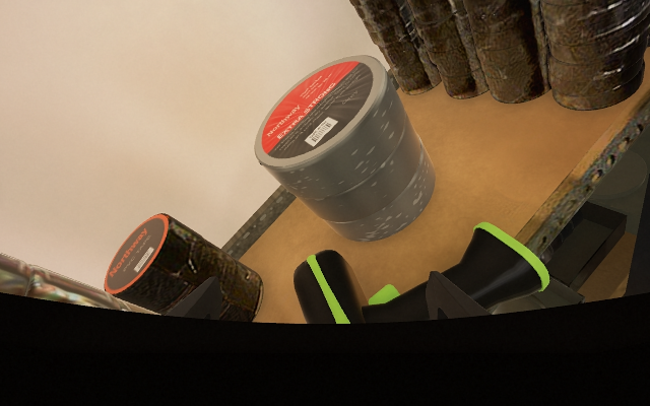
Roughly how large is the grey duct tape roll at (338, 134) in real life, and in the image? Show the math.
Real size ≈ 13.5 cm
Edges: (279, 182), (387, 74)
Size in pixels = √((387 - 279)² + (182 - 74)²) = 153 px
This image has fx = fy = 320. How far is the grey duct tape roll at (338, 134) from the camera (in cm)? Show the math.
Depth = focal length × real size / size in pixels = 320 × 13.5 / 153 = 28.2 cm
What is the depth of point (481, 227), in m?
0.26
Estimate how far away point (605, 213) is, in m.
0.67
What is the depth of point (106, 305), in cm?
19.2
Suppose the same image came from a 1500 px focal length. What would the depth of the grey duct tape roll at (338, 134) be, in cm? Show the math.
Depth = focal length × real size / size in pixels = 1500 × 13.5 / 153 = 132.4 cm
